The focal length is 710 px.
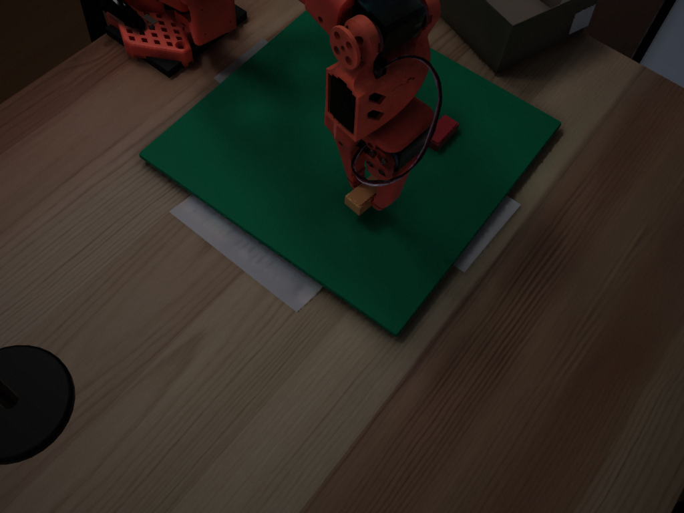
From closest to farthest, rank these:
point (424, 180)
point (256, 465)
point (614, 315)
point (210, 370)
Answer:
point (256, 465) < point (210, 370) < point (614, 315) < point (424, 180)

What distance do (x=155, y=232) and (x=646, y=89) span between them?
0.459m

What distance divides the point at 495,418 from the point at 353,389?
3.94 inches

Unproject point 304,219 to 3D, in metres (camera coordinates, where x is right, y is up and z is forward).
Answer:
(-0.029, 0.029, 0.545)

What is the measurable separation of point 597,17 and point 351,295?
58.9cm

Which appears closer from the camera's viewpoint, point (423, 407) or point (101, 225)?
point (423, 407)

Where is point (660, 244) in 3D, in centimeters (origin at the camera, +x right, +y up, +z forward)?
(25.6, 0.9, 56.6)

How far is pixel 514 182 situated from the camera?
576 mm

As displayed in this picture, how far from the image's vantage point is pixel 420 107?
45.5 centimetres

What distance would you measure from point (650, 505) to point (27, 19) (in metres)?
1.683

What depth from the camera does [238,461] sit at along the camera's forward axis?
46.1cm

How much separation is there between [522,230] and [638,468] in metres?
0.194

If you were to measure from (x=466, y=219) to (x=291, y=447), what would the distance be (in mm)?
222

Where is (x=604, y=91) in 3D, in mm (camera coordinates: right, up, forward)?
(241, 151, 646)

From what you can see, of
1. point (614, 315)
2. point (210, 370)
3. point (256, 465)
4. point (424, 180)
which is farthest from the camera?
point (424, 180)

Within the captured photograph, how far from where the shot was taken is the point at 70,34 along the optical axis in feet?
5.393

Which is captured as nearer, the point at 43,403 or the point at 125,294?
the point at 43,403

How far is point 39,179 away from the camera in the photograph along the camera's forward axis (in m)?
0.560

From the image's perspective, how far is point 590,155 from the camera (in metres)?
0.608

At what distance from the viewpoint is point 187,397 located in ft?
1.577

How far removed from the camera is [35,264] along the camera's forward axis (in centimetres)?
52.3

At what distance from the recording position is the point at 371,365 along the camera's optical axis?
500mm

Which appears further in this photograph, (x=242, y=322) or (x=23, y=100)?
(x=23, y=100)
